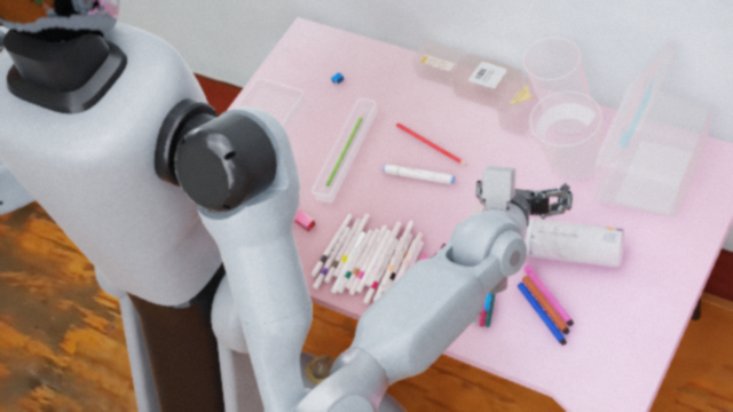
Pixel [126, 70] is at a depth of 4.8 ft.
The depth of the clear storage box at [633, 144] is 6.6 ft.
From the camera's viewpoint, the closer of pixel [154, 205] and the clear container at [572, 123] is pixel [154, 205].
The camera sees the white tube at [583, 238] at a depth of 6.6 ft.
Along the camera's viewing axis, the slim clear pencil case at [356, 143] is 7.4 ft out.
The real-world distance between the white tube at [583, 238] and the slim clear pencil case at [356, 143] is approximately 1.6 ft.
